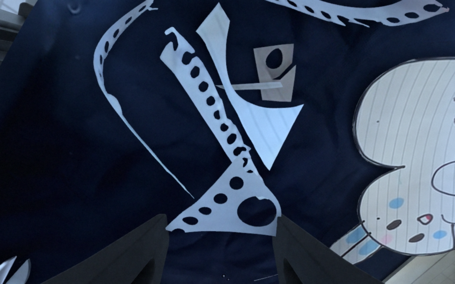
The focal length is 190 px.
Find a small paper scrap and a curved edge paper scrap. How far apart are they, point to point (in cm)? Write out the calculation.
Small paper scrap: pixel (268, 77), depth ≈ 11.2 cm
Curved edge paper scrap: pixel (261, 123), depth ≈ 12.3 cm
Difference in the image plane ≈ 2.6 cm
Depth difference = 12.3 − 11.2 = 1.1 cm
Straight-line distance = √(difference in the image plane² + depth difference²) = √(2.6² + 1.1²) = 2.8 cm
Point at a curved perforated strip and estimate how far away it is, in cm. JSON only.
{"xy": [381, 15], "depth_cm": 10.1}
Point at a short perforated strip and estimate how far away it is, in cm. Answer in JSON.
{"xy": [208, 111], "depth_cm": 11.4}
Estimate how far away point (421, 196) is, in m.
0.142
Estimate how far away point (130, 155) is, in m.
0.123
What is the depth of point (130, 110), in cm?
11.2
